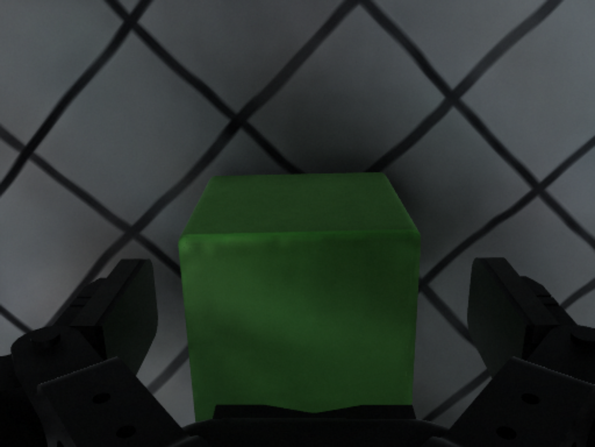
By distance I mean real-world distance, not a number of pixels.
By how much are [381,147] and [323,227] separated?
5.2 cm

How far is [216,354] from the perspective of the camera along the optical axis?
0.13 meters

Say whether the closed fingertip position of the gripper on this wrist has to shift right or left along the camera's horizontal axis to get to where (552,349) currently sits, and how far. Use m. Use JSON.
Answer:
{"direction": "right", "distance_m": 0.041}

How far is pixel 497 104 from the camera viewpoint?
160 mm

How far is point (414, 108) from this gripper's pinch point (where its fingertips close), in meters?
0.06

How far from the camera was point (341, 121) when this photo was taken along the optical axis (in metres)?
0.16

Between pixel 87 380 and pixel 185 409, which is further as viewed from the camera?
pixel 185 409

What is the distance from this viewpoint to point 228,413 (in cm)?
8.9

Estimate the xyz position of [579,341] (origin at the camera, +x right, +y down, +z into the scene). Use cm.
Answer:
(5.0, 2.1, 10.2)

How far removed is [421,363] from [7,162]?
141mm

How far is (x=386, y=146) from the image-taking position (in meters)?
0.16

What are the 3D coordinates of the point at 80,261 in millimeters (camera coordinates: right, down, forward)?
(-66, 12, 175)

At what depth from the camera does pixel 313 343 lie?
125mm

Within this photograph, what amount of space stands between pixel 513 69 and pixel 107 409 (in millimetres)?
133

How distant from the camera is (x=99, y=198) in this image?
0.17 metres

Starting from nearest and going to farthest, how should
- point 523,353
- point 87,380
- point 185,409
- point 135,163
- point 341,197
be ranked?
point 87,380 → point 523,353 → point 341,197 → point 135,163 → point 185,409

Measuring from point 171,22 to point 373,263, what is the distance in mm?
85

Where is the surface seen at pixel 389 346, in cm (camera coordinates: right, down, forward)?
(2.0, 2.7, 12.5)

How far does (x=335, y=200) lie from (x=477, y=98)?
0.179ft

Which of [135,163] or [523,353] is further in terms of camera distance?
[135,163]

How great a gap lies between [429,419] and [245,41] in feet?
0.45

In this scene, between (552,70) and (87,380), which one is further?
(552,70)

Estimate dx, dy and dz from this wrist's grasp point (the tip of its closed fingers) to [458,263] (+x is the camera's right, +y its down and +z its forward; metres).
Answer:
(0.046, -0.004, 0.021)

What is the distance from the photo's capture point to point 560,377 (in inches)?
3.33

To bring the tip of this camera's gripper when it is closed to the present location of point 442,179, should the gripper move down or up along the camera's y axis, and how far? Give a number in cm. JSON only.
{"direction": "up", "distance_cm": 2.9}

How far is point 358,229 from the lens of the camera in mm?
119

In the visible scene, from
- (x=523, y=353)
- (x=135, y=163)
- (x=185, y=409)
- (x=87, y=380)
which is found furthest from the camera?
(x=185, y=409)
